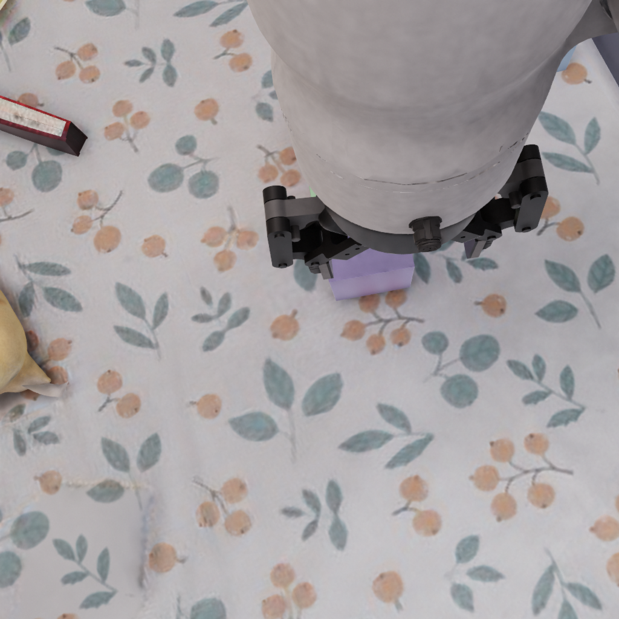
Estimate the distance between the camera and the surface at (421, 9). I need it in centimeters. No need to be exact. 11
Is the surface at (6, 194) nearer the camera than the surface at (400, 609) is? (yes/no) No.
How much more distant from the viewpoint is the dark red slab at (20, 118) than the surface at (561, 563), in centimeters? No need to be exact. 12
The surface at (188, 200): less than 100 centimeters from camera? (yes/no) Yes.
